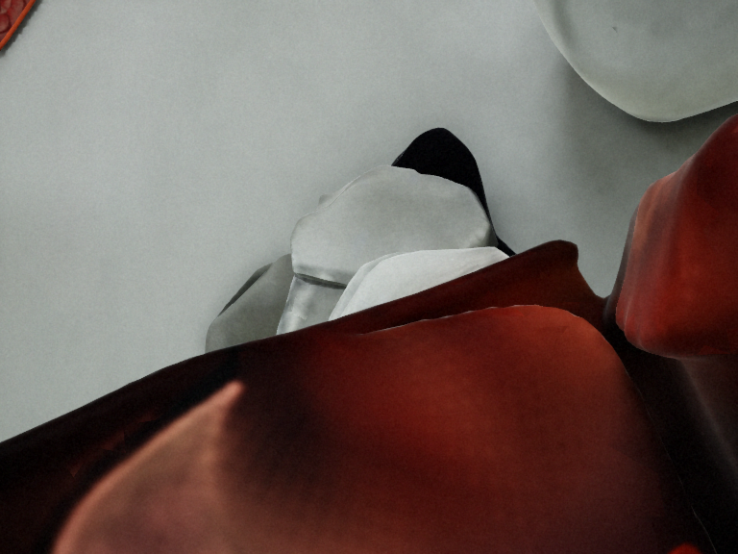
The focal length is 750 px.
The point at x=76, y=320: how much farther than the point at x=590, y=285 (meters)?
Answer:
0.096 metres
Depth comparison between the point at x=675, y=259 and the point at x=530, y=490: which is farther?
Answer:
the point at x=530, y=490
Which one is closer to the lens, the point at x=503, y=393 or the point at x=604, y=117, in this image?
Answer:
the point at x=503, y=393
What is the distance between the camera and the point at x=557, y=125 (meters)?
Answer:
0.382 metres
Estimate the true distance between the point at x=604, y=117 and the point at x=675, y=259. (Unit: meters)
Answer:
0.287 metres
